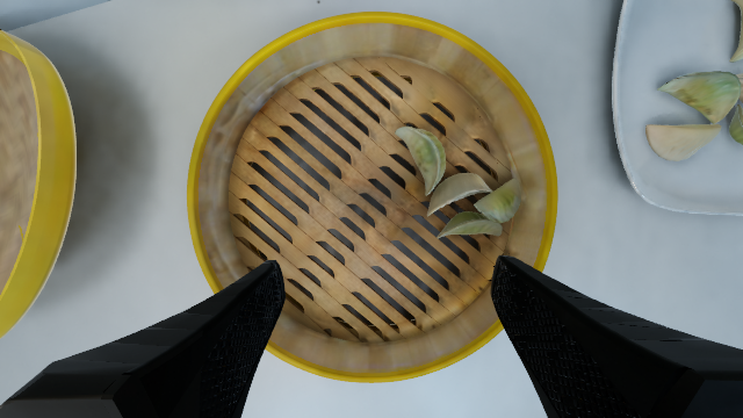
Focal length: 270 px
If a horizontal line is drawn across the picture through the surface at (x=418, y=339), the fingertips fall above it.
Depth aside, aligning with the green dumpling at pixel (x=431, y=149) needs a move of 0.037 m right and 0.039 m up.
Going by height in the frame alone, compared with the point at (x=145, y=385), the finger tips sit higher.
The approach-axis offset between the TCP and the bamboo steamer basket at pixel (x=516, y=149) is 0.119 m.
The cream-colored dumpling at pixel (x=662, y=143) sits 0.298 m from the gripper's fingertips.
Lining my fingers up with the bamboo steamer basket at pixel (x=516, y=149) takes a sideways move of 0.108 m right.
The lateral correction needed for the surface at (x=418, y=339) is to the right.
